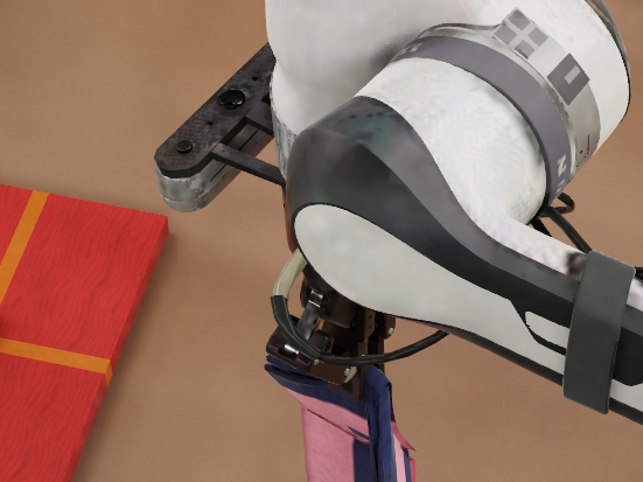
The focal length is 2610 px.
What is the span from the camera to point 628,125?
88.30 inches

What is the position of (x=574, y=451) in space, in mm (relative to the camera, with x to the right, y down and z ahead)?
(197, 163, 2028)

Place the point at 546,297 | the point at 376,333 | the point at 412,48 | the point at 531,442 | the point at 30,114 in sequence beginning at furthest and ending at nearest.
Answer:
1. the point at 30,114
2. the point at 531,442
3. the point at 376,333
4. the point at 412,48
5. the point at 546,297

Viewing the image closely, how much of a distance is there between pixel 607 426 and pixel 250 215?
14.17 inches

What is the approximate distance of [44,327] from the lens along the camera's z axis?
82.38 inches

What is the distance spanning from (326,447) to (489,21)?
0.476 metres

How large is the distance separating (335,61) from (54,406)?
2.913 ft

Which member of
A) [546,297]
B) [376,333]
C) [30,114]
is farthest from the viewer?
[30,114]

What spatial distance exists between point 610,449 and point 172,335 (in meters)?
0.365

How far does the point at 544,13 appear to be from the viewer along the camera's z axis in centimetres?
117.3

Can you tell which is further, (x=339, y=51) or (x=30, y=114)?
(x=30, y=114)

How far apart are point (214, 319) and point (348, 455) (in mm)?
565

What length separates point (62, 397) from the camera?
80.61 inches

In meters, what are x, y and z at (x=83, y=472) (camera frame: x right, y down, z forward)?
(-0.185, 0.179, 2.027)

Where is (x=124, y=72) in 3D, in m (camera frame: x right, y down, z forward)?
(-0.174, -0.148, 2.297)

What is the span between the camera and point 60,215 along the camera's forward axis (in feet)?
7.110

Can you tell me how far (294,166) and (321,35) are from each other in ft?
0.259

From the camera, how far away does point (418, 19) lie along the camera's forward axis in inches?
46.74

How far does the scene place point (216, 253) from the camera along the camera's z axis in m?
2.163

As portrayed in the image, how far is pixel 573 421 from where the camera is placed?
6.712 feet

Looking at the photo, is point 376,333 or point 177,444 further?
point 177,444

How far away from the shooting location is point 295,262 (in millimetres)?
1295

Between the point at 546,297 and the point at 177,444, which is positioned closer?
the point at 546,297
